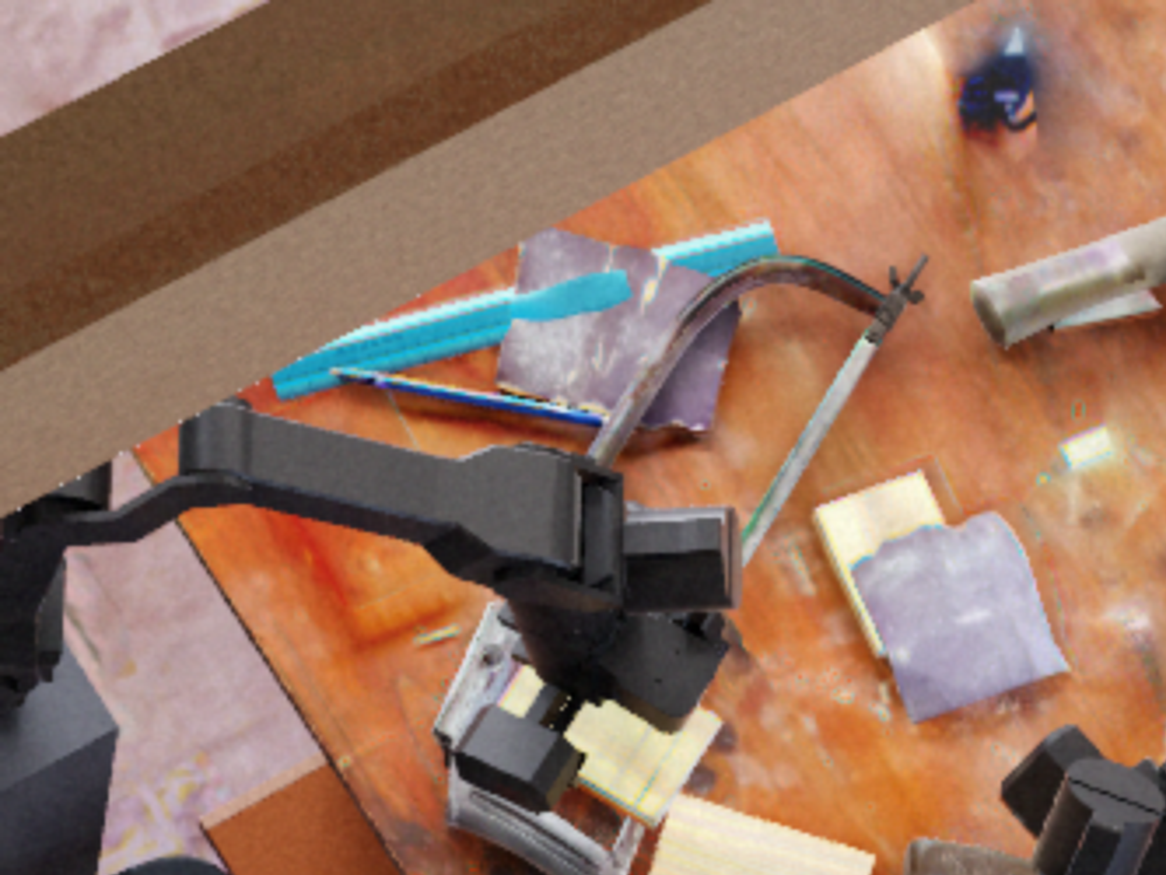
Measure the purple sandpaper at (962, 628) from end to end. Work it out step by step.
Real size ≈ 10.7 cm
Endpoints: (924, 528), (988, 696)
Size in pixels = √((988 - 924)² + (696 - 528)²) = 180 px
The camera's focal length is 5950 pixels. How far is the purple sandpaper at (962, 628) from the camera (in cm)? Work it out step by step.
Distance from the camera = focal length × real size / size in pixels = 5950 × 10.7 / 180 = 353.7 cm
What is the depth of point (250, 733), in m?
4.31
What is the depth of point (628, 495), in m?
3.52
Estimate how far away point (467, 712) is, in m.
3.43
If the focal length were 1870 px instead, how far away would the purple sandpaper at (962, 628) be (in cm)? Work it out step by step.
Distance from the camera = focal length × real size / size in pixels = 1870 × 10.7 / 180 = 111.2 cm
